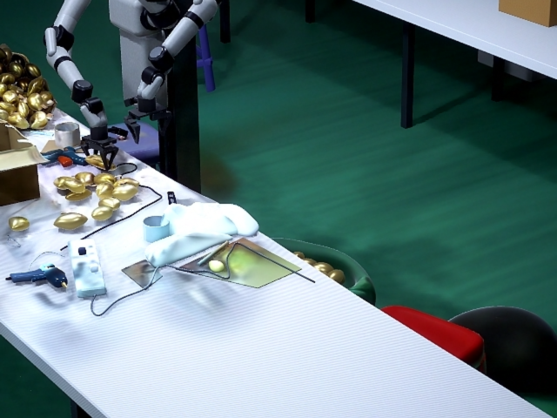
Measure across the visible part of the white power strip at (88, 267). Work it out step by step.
True span: about 8.2 cm
Edges: (72, 270), (100, 265)
Span in pixels = sqrt((100 - 72)^2 + (270 - 265)^2) = 28 px
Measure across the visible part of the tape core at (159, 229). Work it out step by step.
True span: about 7.9 cm
Edges: (142, 229), (169, 229)
Span in pixels = 169 - 142 = 27 px
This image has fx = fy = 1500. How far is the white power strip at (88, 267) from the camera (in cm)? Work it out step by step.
Distance from the camera = focal length * true span / span in pixels = 1500 * 8.2 / 28 = 439.3 cm
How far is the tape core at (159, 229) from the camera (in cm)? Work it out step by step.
Distance from the camera = focal length * true span / span in pixels = 1500 * 7.9 / 27 = 438.9 cm
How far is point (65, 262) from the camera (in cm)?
431.4
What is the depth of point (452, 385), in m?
3.694
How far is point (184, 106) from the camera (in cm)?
518.6
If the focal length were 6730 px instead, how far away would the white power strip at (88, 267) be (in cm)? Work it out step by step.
Distance from the camera = focal length * true span / span in pixels = 6730 * 8.2 / 28 = 1970.9 cm
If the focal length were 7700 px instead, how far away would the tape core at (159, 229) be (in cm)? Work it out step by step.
Distance from the camera = focal length * true span / span in pixels = 7700 * 7.9 / 27 = 2253.0 cm
